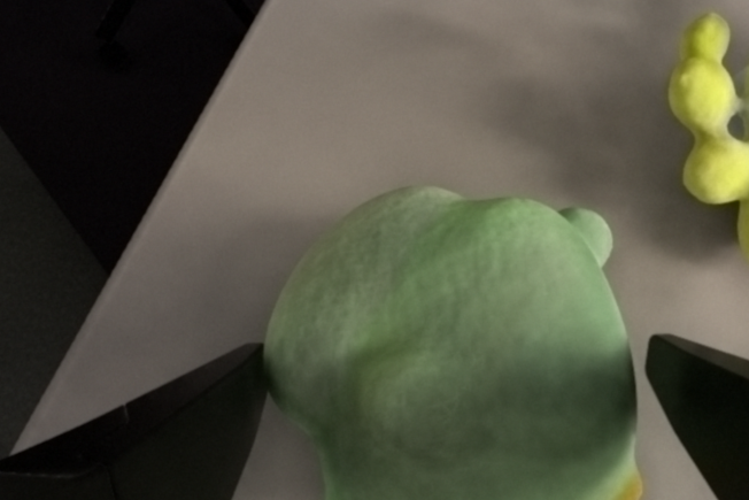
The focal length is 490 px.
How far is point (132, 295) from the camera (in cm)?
15.9
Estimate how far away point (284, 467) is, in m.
0.137
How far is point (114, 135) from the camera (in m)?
1.099
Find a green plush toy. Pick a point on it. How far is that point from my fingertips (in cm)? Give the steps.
Where the fingertips would meet: pixel (457, 361), depth ≈ 11.2 cm
Green plush toy: pixel (456, 427), depth ≈ 8.2 cm
Forward = object depth − fingertip depth = 8.2 − 11.2 = -3.0 cm
Right of the fingertips ≈ -0.3 cm
Down from the fingertips ≈ 0.5 cm
Distance = √(forward² + right² + down²) = √((-3.0)² + (-0.3)² + 0.5²) = 3.1 cm
